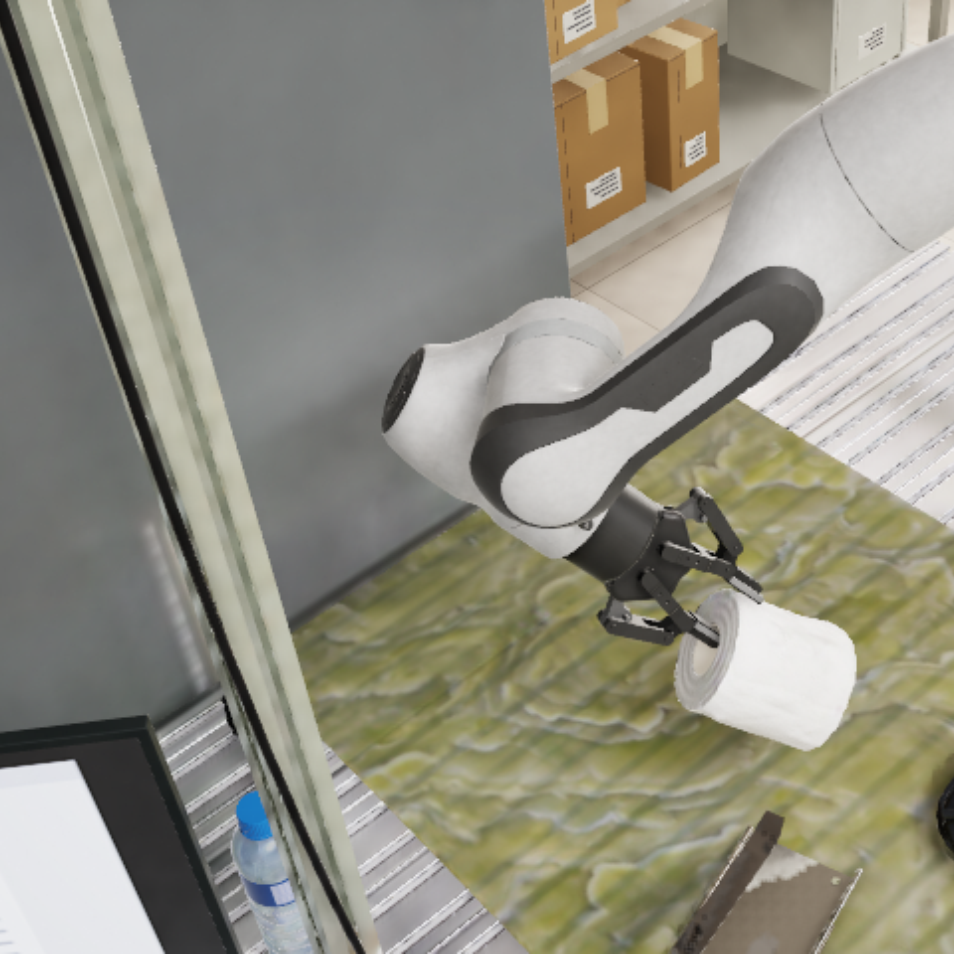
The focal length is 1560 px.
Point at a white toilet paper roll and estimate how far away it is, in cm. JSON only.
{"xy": [776, 674], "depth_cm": 122.2}
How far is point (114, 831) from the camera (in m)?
0.956
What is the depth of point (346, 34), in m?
1.222
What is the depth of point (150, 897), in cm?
100.4
